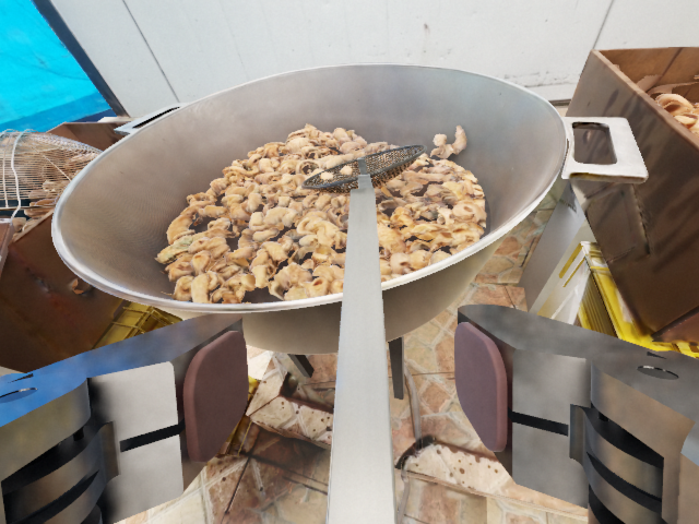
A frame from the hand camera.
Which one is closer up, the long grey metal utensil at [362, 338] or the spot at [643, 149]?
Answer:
The long grey metal utensil at [362, 338].
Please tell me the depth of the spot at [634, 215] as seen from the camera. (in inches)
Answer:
13.5 in.
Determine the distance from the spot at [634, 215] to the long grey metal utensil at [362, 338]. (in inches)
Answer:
17.2 in.
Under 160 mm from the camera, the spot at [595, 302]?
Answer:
Nope.
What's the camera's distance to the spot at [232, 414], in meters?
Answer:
0.087 m.
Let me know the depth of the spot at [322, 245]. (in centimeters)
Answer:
35.6 cm.
